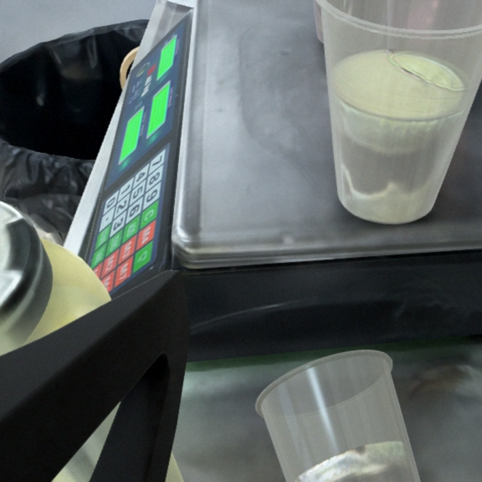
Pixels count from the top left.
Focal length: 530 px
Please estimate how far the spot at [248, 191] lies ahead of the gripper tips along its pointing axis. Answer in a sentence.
Only counting the approach direction, the spot at [248, 191] is forward of the fingertip plane by 18.4 cm.
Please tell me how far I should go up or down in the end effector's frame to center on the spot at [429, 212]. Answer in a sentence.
The TCP, moving up or down in the tool frame to center on the spot at [429, 212], needs to go 7.6 cm down.
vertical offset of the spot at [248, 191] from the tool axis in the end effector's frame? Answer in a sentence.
The TCP, moving up or down in gripper coordinates to center on the spot at [248, 191], needs to go 7.1 cm down.
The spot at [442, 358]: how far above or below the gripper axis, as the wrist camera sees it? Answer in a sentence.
In the gripper's frame, the spot at [442, 358] sits relative to its pointing line, up or down, at 19.4 cm down.
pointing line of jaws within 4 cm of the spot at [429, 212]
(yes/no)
no
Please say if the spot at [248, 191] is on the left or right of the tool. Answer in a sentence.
For alignment with the spot at [248, 191], the direction of travel is left.
